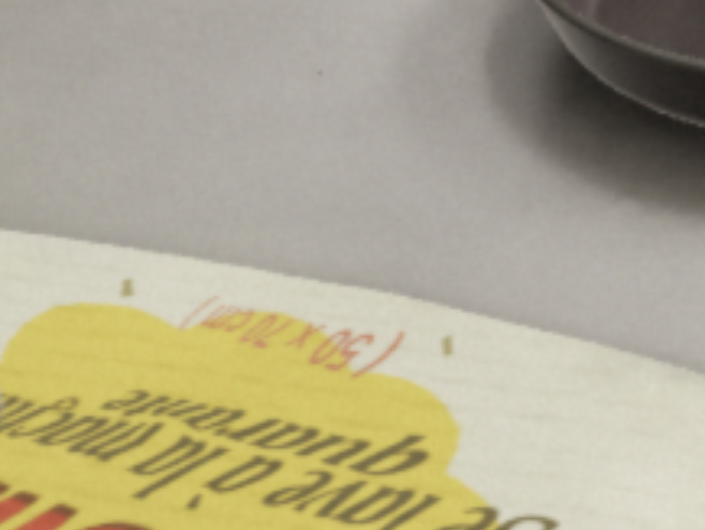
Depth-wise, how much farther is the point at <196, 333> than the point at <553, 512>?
By about 0.104 m.
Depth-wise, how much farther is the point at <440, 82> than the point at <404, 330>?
By about 0.163 m.
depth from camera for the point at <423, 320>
About 0.621 m from the camera.
